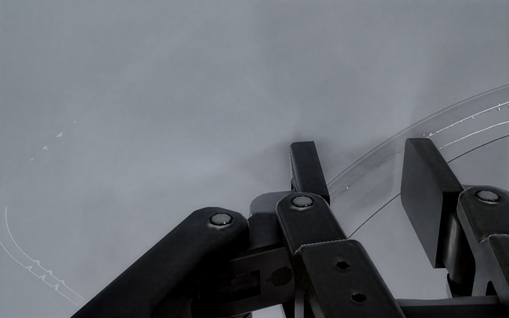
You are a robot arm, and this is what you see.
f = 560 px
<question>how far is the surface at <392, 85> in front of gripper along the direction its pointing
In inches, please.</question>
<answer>The surface at <392, 85>: 0.3 in.</answer>
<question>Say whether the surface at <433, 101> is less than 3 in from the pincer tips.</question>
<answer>Yes</answer>
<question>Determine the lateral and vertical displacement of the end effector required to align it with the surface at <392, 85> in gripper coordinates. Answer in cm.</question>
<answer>It's 1.0 cm right and 2.3 cm up in the gripper's frame.</answer>
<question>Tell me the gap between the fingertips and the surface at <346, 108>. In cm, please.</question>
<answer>Around 1.8 cm to the surface at <346, 108>.</answer>
